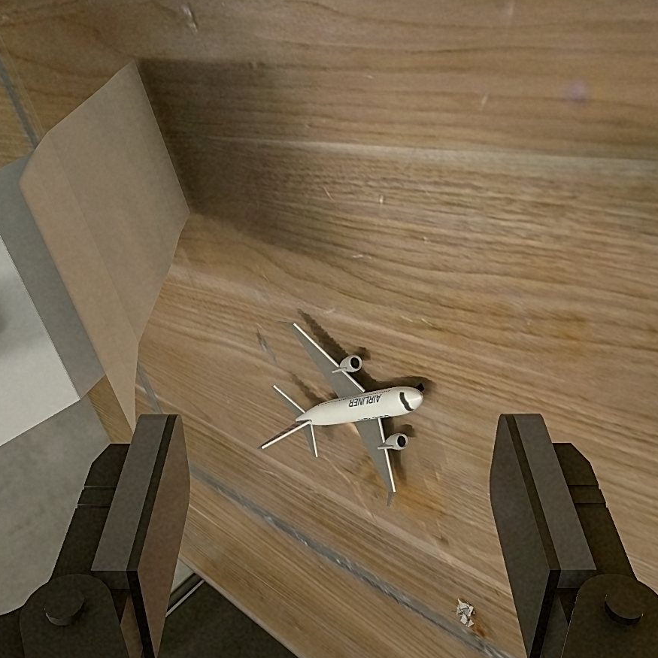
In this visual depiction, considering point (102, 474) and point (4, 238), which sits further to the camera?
point (4, 238)

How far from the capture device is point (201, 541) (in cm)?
97.8

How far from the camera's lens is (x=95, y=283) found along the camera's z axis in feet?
1.091

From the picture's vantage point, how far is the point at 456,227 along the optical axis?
36.5cm

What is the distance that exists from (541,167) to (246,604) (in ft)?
2.604

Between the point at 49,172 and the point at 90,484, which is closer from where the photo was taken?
the point at 90,484

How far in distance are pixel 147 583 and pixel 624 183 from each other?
0.232 meters

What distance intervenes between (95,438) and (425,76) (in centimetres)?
83.4

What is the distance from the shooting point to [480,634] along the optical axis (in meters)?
0.552

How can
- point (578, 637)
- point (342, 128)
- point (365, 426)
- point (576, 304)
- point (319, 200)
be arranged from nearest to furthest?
1. point (578, 637)
2. point (576, 304)
3. point (342, 128)
4. point (319, 200)
5. point (365, 426)

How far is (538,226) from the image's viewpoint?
328mm

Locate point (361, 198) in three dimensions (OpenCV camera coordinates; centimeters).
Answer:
(1.6, -6.5, 40.5)

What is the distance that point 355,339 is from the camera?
0.478 metres

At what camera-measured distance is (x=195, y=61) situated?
45.5 centimetres

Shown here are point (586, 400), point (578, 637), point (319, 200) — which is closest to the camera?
point (578, 637)

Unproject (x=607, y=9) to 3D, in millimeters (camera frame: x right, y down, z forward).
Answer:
(89, -102, 261)

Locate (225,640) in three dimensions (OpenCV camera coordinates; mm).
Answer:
(-133, 397, 1032)

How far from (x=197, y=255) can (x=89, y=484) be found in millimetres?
456

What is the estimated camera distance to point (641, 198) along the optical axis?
0.940ft

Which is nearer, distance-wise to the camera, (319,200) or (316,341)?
(319,200)

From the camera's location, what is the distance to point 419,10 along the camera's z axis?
0.318 meters

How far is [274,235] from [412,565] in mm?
258
